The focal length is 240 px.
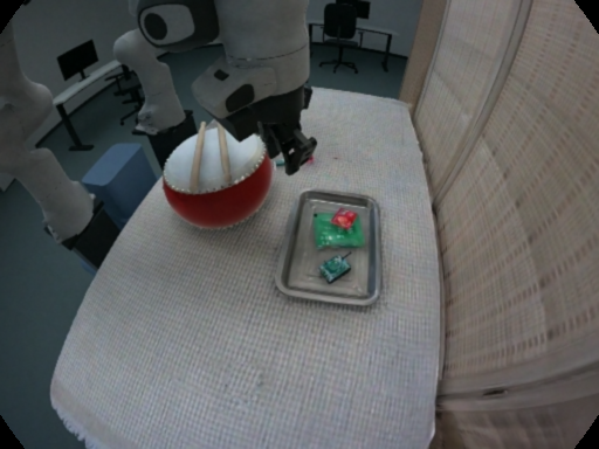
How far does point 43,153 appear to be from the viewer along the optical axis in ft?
1.051

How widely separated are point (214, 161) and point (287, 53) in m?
0.284

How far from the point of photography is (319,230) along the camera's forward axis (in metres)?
0.486

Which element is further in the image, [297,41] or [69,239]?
[69,239]

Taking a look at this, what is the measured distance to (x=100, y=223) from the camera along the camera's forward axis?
0.528 meters

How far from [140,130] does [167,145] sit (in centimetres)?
13.7

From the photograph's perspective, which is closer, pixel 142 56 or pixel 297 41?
pixel 297 41

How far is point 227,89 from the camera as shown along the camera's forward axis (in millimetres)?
195

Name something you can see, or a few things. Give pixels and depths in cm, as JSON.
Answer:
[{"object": "small red packet", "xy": [342, 215], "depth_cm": 49.7}, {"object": "wooden drumstick", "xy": [201, 136], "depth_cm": 45.7}, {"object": "green packet", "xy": [328, 232], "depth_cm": 48.3}, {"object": "silver metal tray", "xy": [294, 271], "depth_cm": 43.7}]

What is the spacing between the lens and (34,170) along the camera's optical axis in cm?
30.0

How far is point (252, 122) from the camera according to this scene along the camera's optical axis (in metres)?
0.224

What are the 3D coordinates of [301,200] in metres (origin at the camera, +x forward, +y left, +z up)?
(0.529, -0.004, 0.052)

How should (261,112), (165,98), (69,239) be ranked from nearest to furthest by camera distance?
(261,112), (69,239), (165,98)

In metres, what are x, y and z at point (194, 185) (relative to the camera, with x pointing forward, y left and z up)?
(0.364, 0.168, 0.063)

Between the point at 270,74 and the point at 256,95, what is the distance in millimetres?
26

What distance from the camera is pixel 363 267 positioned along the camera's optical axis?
1.456 feet

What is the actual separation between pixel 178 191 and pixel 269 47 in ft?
1.016

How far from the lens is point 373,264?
43.2cm
